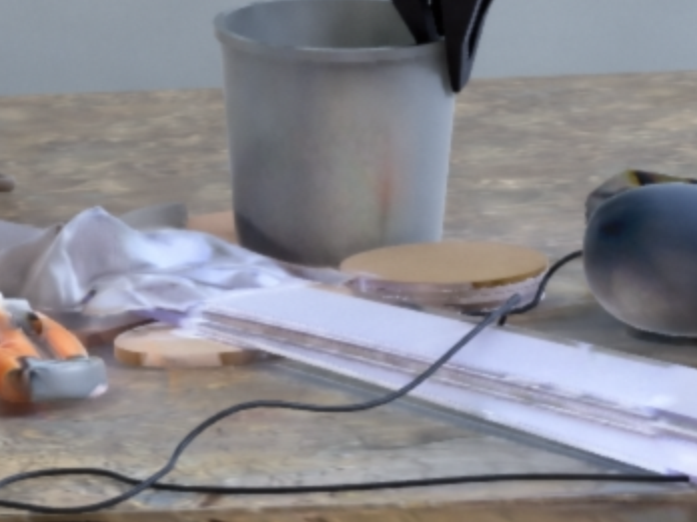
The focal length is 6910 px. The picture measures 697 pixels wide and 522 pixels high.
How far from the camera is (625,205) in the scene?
9.901 ft

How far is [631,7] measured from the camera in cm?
385.3

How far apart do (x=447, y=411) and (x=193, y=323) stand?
184 millimetres

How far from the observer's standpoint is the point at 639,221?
9.860ft

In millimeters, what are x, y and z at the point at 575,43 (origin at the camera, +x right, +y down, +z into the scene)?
(127, -122, 3857)

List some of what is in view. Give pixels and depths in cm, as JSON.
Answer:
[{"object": "black power cable", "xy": [195, 433], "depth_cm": 280.9}, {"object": "white crumpled plastic bag", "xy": [157, 243], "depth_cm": 312.2}, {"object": "orange utility knife", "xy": [57, 355], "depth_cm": 297.7}]

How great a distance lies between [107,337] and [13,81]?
0.818 meters

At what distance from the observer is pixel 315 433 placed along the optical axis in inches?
113.26

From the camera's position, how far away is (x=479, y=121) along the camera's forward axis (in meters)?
3.556

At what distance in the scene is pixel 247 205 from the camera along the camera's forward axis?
10.458ft

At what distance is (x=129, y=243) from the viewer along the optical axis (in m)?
3.111

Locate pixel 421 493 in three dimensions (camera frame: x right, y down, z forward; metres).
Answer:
(0.029, 0.093, 2.766)

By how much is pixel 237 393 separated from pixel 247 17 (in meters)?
0.318

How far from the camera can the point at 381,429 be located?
287.9 cm
